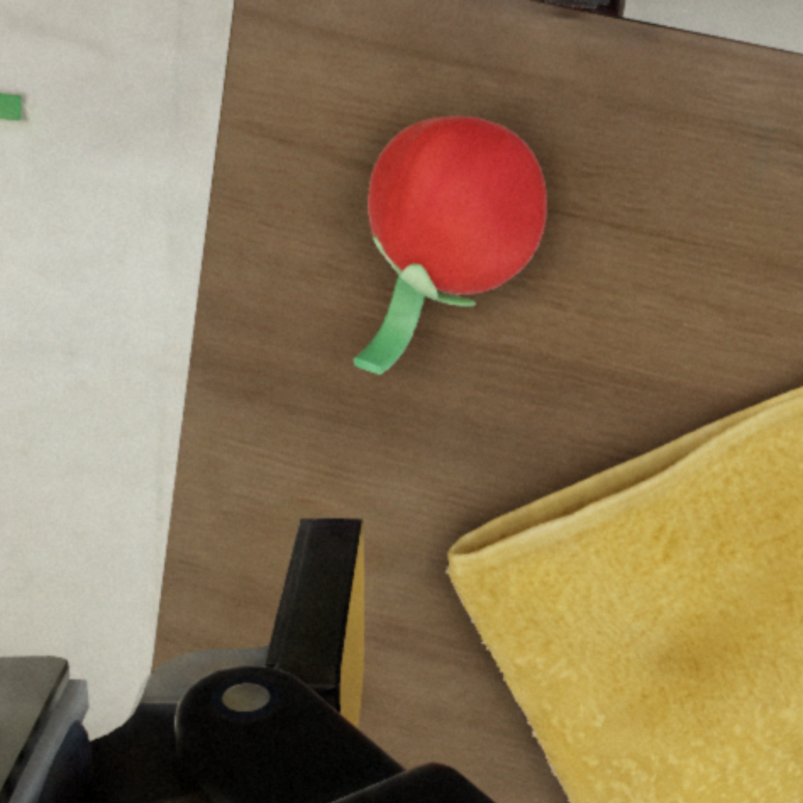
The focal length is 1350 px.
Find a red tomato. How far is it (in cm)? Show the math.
Location: (454, 221)
Edge pixels: (374, 241), (533, 254)
Span in pixels = sqrt((533 - 374)^2 + (254 - 241)^2) = 160 px
Physical span: about 4.7 cm
Distance from the camera = focal length * physical span / span in pixels = 1350 * 4.7 / 160 = 39.7 cm
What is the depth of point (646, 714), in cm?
44.9
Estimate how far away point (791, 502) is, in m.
0.427
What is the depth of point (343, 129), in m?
0.424
